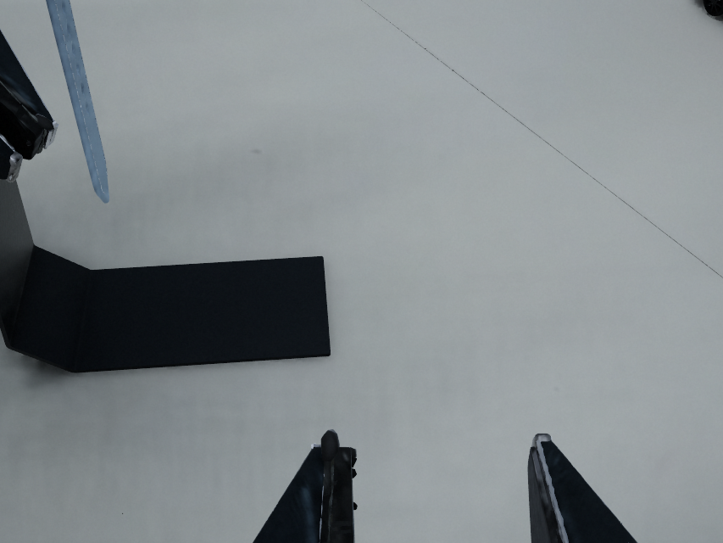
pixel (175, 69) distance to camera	51.1 cm
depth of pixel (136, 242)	41.6 cm
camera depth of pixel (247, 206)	43.2 cm
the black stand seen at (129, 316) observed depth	38.2 cm
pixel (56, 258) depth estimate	39.2 cm
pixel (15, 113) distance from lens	15.3 cm
